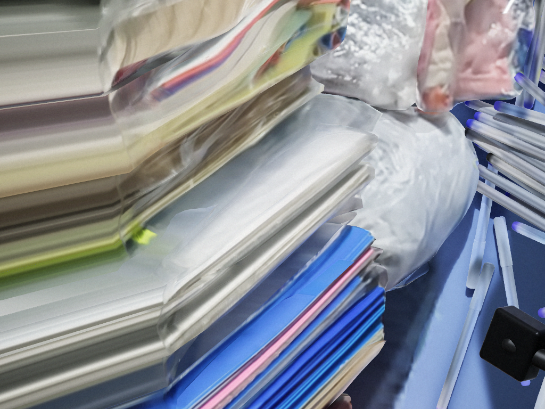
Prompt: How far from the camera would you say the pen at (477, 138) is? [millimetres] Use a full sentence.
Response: The depth of the pen at (477, 138) is 1550 millimeters.

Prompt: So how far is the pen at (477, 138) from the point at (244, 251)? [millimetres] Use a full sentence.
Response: In the real scene, the pen at (477, 138) and the point at (244, 251) are separated by 537 millimeters, point to point.

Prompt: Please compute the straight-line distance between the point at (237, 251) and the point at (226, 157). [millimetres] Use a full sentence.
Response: From the point at (237, 251) to the point at (226, 157) it is 80 millimeters.

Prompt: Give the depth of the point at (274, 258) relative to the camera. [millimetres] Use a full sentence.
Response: Along the camera's viewing axis, the point at (274, 258) is 1081 millimeters out.

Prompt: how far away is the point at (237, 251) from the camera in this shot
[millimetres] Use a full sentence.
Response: The range from the camera to the point at (237, 251) is 1048 millimeters.

